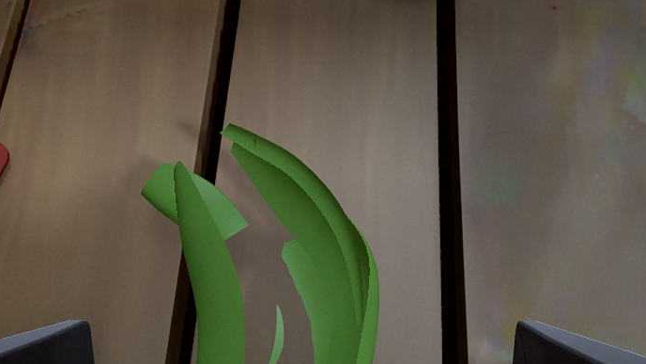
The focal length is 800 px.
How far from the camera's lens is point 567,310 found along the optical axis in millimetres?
160

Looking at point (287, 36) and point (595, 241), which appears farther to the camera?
point (287, 36)

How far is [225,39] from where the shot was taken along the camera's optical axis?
24.56 inches

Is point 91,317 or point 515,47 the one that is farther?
point 515,47

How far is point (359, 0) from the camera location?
7.71 inches

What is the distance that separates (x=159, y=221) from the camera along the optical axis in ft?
0.558

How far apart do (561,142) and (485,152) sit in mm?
17

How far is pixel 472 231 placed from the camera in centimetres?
16.8

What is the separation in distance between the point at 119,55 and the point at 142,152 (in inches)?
1.08

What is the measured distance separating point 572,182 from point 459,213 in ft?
0.084

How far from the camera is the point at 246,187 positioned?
0.569 feet

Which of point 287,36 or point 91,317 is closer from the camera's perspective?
point 91,317

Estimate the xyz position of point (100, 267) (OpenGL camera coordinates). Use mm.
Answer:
(-46, -18, -166)

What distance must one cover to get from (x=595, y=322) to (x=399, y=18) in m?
0.084

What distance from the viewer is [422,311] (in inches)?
6.31

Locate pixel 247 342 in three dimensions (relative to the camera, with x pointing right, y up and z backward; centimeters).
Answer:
(-1.5, -3.2, -15.8)

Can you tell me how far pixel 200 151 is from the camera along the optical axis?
0.181 metres

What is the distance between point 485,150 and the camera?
17.7 centimetres

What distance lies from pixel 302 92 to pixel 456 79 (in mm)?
36

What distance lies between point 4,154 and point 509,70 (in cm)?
11.5

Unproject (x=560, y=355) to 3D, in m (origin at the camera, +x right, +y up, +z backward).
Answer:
(0.028, -0.020, -0.093)
